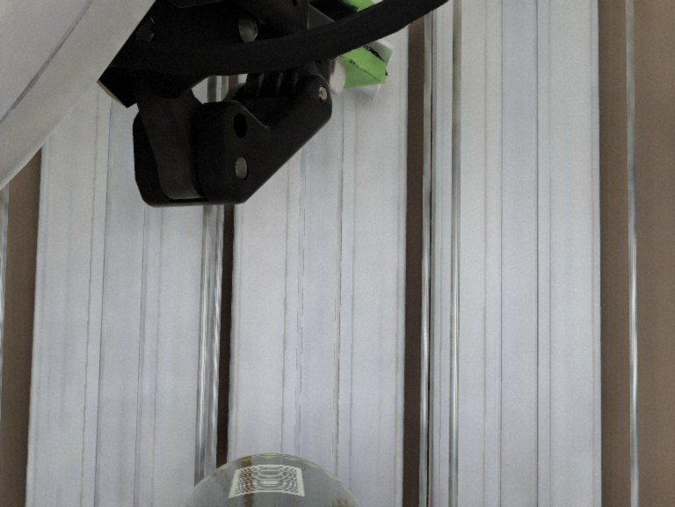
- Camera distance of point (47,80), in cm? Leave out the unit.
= 9.3
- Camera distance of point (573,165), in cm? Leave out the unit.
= 34.2
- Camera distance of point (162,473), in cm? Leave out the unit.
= 32.2
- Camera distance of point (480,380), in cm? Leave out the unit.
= 33.3
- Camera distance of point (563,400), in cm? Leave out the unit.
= 33.4
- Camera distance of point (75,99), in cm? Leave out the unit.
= 9.9
